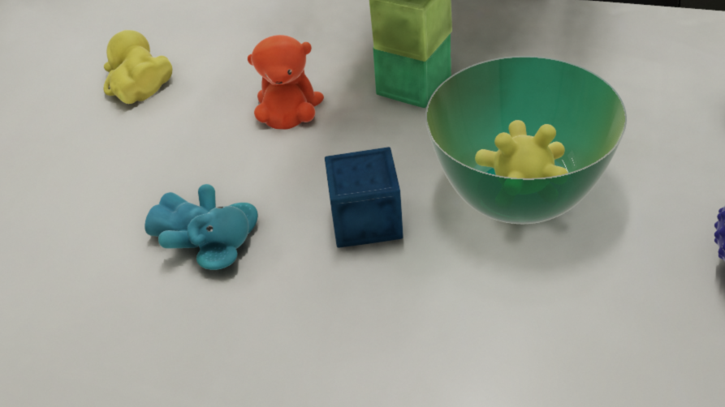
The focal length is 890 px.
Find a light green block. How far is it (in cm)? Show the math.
Pixel: (416, 14)
Endpoints: (371, 20), (451, 17)
Size in the image = sqrt((451 - 371)^2 + (20 - 17)^2) = 80 px
Real size: about 7.5 cm
Distance from the camera = focal length * real size / size in the image = 890 * 7.5 / 80 = 83.4 cm
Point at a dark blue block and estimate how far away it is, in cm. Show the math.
Pixel: (355, 197)
Endpoints: (358, 151), (371, 243)
Size in the image = sqrt((371 - 358)^2 + (243 - 151)^2) = 93 px
Real size: about 7.5 cm
Distance from the camera = focal length * real size / size in the image = 890 * 7.5 / 93 = 71.8 cm
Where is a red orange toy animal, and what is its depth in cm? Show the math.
Pixel: (286, 111)
Endpoints: (280, 34), (291, 127)
Size in the image = sqrt((291 - 280)^2 + (127 - 34)^2) = 94 px
Real size: about 8.7 cm
Distance from the camera = focal length * real size / size in the image = 890 * 8.7 / 94 = 82.4 cm
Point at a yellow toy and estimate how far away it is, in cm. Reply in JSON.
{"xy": [123, 57], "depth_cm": 90.6}
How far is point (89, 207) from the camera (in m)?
0.79
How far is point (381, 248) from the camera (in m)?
0.71
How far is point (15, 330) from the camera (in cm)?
69.7
